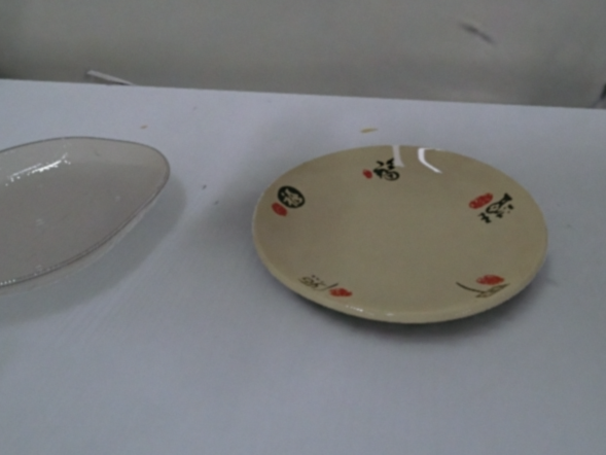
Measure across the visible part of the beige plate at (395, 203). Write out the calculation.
Actual size ≈ 15.0 cm
Edges: (253, 234), (548, 234)
Size in the image = 548 - 253 = 295 px
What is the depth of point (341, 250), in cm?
23.1
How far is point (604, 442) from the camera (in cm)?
15.0
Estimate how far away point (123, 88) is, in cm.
45.5
